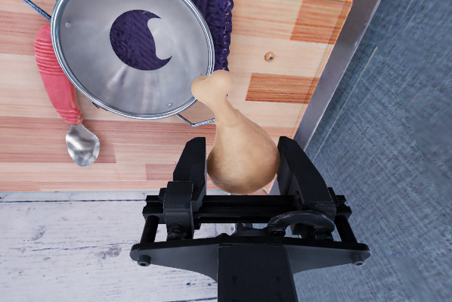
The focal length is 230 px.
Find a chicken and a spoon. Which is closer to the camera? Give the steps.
Chicken: at (229, 168), depth ~ 12.8 cm
Spoon: at (86, 143), depth ~ 23.1 cm
Compare the depths: 12.8 < 23.1
Answer: chicken
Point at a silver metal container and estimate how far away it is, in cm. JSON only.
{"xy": [75, 40], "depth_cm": 14.9}
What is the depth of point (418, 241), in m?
0.18
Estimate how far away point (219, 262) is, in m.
0.09
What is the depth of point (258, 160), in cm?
12.4
